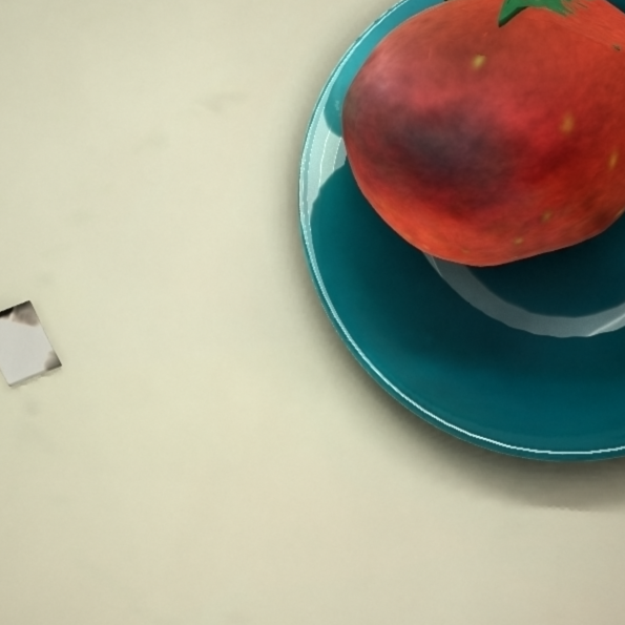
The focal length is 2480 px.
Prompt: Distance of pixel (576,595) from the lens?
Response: 0.438 metres

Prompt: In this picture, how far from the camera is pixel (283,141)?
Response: 0.474 metres

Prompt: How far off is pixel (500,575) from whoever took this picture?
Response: 0.441 metres

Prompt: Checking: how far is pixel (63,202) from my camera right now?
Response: 0.475 metres

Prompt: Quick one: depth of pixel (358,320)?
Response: 0.449 metres

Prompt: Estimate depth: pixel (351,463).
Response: 0.451 metres

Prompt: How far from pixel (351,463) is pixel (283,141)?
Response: 0.066 metres

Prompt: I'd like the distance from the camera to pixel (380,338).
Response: 0.448 metres

